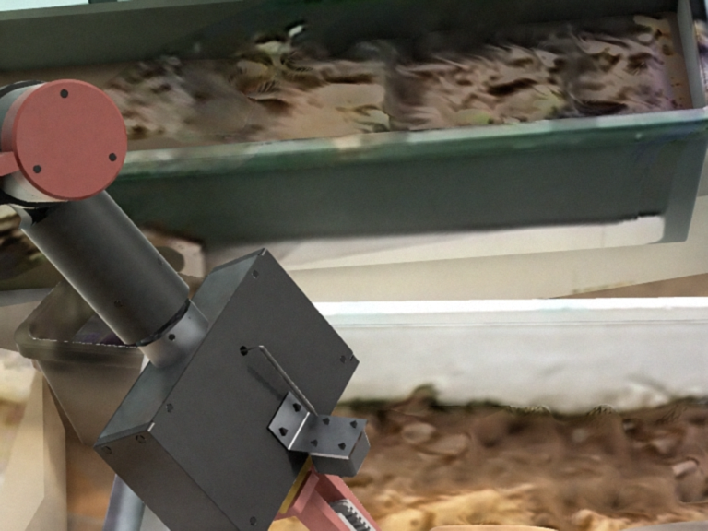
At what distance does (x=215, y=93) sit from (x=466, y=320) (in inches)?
11.19

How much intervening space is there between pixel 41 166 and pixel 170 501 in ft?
0.643

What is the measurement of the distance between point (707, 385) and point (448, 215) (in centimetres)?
21.0

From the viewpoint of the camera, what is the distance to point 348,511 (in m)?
0.896

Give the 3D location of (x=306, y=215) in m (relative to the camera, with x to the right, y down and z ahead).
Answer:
(-0.031, -0.033, 1.087)

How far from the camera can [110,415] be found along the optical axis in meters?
1.109

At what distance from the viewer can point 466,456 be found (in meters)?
0.979

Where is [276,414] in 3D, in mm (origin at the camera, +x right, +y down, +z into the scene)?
(-40, 77, 853)

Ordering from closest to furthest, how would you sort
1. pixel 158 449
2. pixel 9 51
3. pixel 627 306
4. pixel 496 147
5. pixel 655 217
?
pixel 158 449
pixel 627 306
pixel 496 147
pixel 655 217
pixel 9 51

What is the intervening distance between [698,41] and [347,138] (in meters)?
0.236

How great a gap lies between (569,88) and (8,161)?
1.597 feet

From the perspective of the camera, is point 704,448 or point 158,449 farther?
point 704,448

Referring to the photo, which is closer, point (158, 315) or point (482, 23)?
point (158, 315)

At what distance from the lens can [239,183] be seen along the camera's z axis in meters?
1.062

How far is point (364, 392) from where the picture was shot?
1.014m

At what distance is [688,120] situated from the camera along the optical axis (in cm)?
100.8

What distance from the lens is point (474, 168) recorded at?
105.1 centimetres

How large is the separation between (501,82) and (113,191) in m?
0.269

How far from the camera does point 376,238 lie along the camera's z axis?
1.105 m

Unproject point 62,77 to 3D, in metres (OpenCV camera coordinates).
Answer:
(-0.207, -0.133, 1.169)

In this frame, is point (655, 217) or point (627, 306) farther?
point (655, 217)

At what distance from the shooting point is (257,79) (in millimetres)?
1162

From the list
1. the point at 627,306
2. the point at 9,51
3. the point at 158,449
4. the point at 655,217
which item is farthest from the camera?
the point at 9,51
